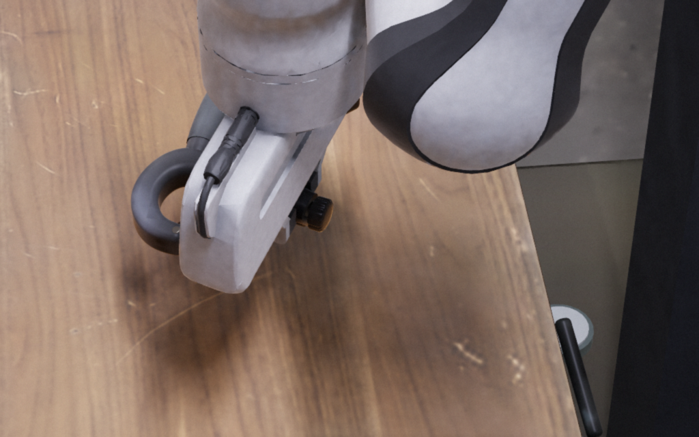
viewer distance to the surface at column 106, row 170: 4.8ft
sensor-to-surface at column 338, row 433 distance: 4.3ft
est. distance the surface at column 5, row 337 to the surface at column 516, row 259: 1.0ft
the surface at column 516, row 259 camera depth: 4.6ft
